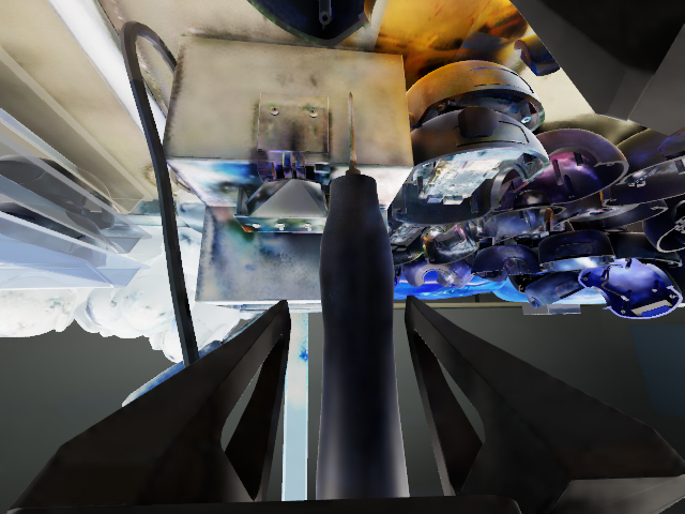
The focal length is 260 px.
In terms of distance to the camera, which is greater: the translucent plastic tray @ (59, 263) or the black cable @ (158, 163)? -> The translucent plastic tray.
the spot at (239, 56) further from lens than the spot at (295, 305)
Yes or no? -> No.
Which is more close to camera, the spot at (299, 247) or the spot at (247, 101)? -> The spot at (247, 101).
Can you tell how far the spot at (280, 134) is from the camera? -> About 5.1 inches.
